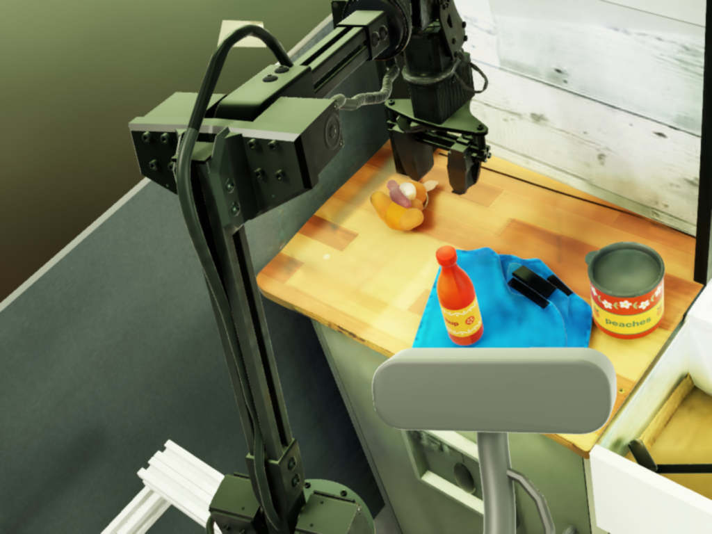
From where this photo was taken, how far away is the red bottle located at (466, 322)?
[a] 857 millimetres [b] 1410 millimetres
[a] 857 millimetres
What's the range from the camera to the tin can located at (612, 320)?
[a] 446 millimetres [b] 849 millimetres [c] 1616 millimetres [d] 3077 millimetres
[b] 849 millimetres
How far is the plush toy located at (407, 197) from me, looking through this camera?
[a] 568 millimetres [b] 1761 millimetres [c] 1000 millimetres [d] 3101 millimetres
[c] 1000 millimetres
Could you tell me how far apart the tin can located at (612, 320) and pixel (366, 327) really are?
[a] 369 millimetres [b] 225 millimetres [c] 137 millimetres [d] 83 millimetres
[b] 225 millimetres
